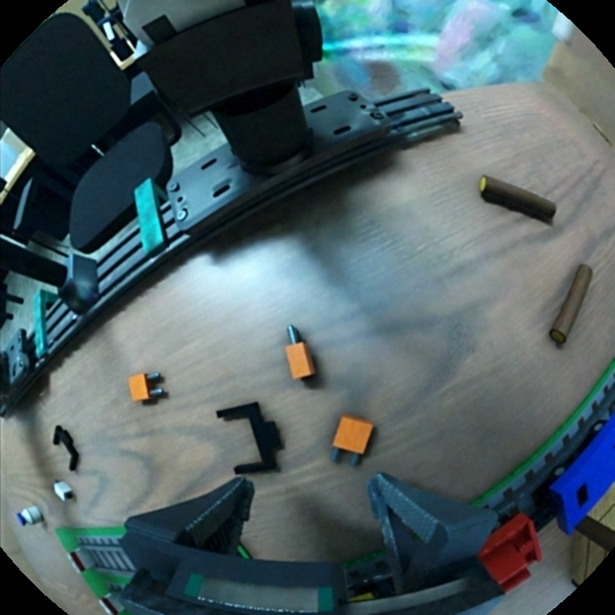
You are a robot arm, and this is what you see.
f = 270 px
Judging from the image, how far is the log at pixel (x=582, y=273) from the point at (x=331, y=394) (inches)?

10.1 inches.

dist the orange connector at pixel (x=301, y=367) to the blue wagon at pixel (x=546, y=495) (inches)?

9.1 inches.

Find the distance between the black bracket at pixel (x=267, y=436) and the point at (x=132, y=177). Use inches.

34.4 inches.

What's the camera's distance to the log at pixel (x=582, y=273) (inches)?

6.0 inches.

